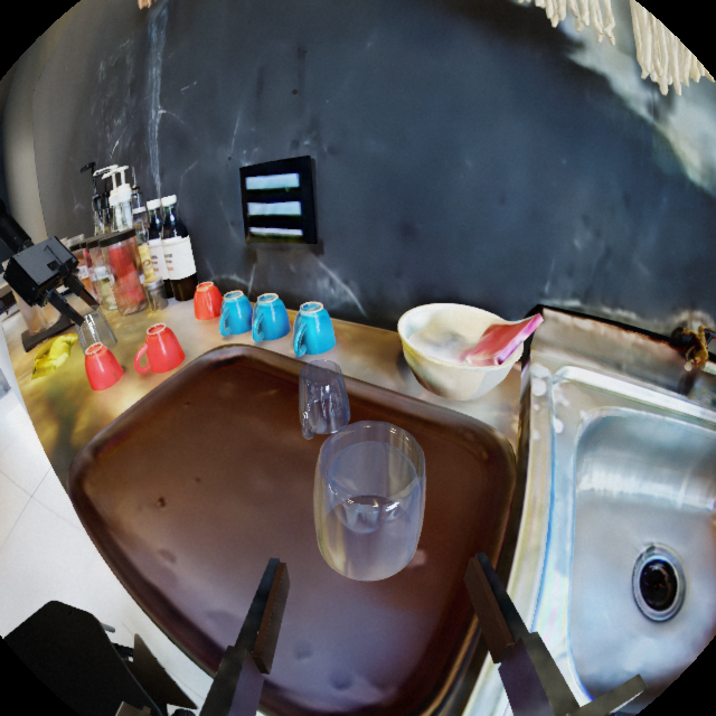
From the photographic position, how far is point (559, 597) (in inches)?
5.76

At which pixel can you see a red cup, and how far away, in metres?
[102, 357], 0.348 metres

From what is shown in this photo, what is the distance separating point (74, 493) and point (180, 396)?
0.183 m

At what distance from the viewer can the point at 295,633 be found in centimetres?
14.8

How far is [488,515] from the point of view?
0.702ft

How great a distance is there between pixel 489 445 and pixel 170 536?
29.9 cm

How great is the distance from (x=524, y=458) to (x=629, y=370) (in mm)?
247

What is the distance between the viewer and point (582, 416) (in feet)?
0.985

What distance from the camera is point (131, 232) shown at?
507 mm

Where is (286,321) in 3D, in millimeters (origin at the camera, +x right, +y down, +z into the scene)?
(-109, -56, 470)

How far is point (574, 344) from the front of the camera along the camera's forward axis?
0.351 meters

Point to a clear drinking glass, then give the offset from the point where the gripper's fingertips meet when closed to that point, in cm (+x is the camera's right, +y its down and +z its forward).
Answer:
(377, 544), offset (0.2, 1.2, 4.3)

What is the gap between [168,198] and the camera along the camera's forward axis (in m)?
0.492

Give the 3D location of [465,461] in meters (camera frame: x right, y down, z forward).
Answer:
(0.102, 0.098, 0.271)

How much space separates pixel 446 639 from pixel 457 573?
0.178 feet

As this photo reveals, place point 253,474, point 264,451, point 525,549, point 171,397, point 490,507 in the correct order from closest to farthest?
1. point 525,549
2. point 490,507
3. point 253,474
4. point 264,451
5. point 171,397

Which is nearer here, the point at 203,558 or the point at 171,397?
the point at 203,558

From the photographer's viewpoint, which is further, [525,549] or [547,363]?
[547,363]

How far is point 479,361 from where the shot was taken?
320 mm
